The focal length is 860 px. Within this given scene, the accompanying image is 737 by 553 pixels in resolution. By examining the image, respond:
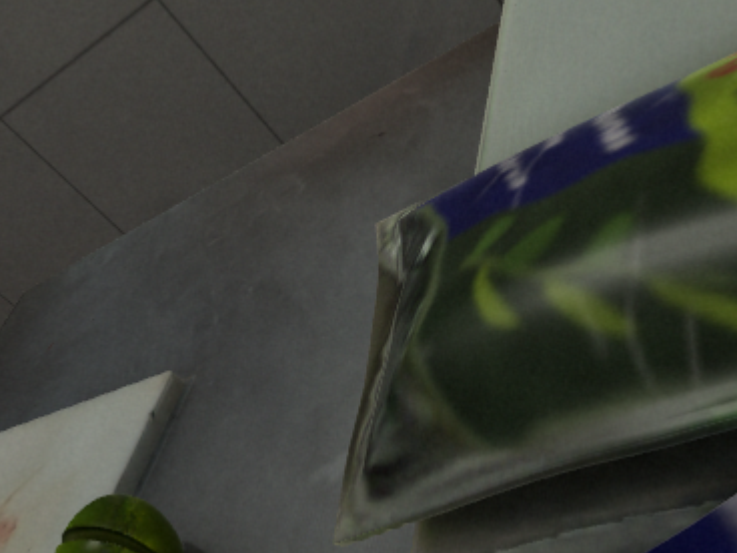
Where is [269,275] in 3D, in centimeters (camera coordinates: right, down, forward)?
(-5.7, 0.0, 49.4)

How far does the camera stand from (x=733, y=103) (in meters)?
0.132

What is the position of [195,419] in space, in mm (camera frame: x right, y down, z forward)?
(-89, 73, 431)

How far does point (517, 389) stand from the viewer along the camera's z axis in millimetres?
126

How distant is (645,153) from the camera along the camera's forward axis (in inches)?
5.30

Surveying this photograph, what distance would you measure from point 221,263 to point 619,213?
1.459 ft

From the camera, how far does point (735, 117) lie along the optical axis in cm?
12.9

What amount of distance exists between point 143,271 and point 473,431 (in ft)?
1.770

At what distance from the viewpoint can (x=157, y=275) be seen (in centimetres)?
61.1

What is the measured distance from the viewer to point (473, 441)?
12.8 cm

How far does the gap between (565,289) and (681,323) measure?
0.71 inches

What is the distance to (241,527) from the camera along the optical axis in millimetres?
344

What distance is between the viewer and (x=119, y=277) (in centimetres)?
66.0

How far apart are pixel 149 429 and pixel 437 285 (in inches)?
12.78

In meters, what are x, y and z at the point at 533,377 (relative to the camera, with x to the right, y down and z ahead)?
(0.024, 0.015, 0.125)

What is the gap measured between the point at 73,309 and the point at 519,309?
60.7 centimetres

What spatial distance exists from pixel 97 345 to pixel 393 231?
43.7 centimetres

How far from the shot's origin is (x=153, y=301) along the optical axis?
1.905 feet
